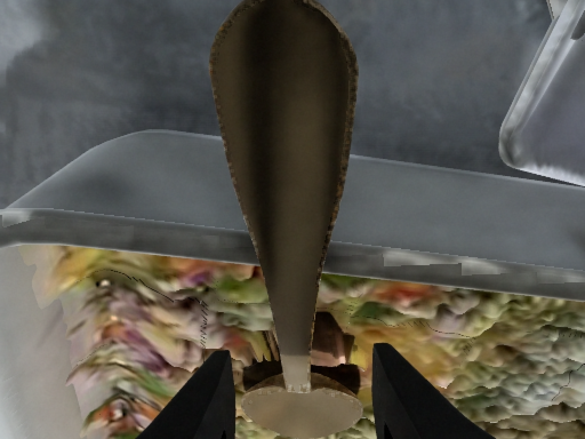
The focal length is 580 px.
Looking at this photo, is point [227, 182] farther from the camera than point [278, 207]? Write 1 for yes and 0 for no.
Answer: 1
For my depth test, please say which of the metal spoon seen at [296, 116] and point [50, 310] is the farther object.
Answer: point [50, 310]
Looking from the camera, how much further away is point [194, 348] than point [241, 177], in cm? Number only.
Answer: 9.7
